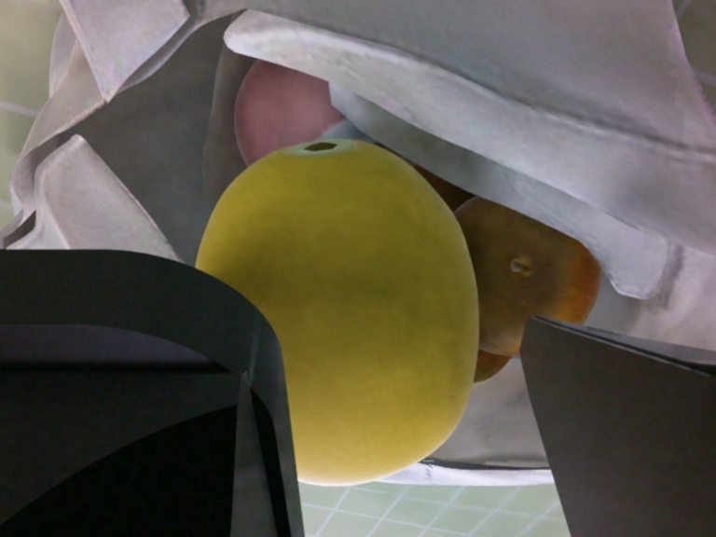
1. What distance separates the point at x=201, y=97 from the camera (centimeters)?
22.8 centimeters, roughly.
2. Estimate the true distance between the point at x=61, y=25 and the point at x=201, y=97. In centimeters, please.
6.5 centimeters or so.
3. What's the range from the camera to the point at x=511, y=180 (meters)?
Estimated at 0.141 meters.
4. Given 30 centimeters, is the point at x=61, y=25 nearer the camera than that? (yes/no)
yes
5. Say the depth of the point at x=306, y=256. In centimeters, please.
Its depth is about 11.6 centimeters.
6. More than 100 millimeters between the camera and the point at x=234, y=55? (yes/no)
yes
